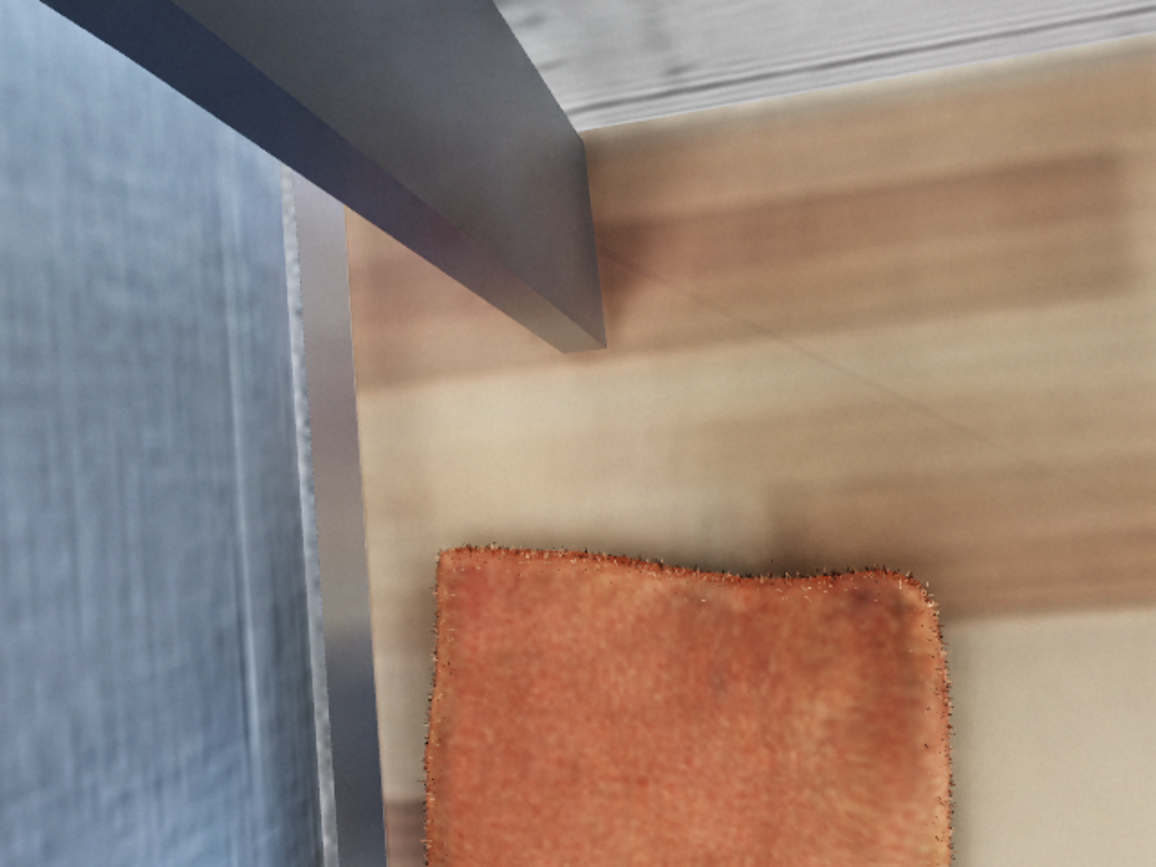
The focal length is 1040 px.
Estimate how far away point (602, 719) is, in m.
0.210
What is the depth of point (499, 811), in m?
0.212
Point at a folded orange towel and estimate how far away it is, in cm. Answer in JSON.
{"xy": [745, 755], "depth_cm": 20.0}
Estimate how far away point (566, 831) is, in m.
0.208
